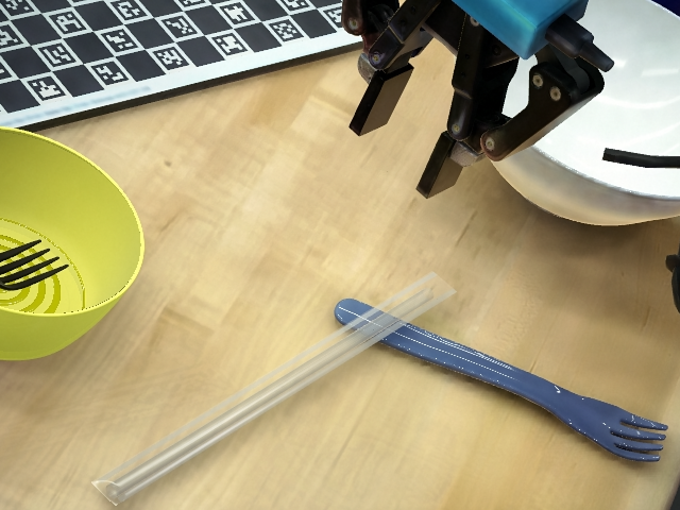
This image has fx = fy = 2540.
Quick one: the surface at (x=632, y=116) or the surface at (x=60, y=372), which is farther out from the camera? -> surface at (x=632, y=116)
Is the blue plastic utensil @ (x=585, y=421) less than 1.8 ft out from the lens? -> no
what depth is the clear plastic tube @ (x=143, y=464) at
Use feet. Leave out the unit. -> 3.7
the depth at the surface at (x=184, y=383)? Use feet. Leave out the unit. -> 3.9
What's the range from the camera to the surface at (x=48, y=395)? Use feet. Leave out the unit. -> 3.7
